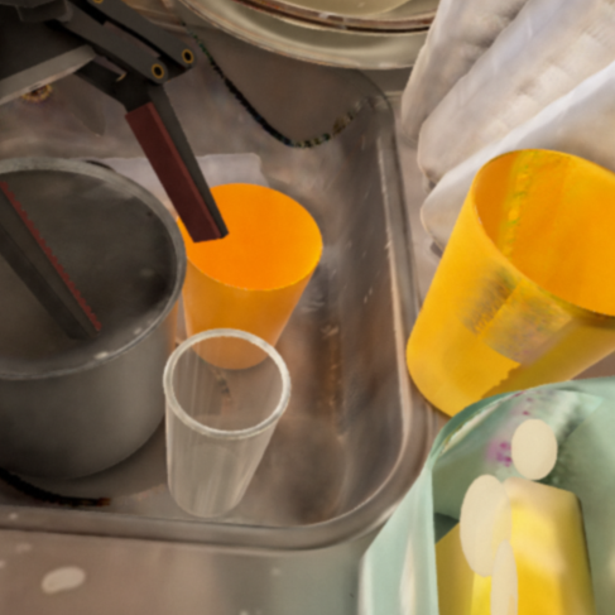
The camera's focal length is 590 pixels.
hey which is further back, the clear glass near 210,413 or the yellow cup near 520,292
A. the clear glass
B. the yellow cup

A

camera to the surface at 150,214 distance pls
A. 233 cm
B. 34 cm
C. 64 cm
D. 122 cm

B

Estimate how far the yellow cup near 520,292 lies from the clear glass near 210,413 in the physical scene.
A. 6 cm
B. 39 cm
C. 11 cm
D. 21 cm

D

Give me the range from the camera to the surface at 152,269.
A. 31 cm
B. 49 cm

A

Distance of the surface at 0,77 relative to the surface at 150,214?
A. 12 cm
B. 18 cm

A

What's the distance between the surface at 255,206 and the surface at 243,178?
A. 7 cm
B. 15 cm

A

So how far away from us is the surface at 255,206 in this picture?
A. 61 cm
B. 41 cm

B

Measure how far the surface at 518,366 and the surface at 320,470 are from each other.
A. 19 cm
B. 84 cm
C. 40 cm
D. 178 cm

A

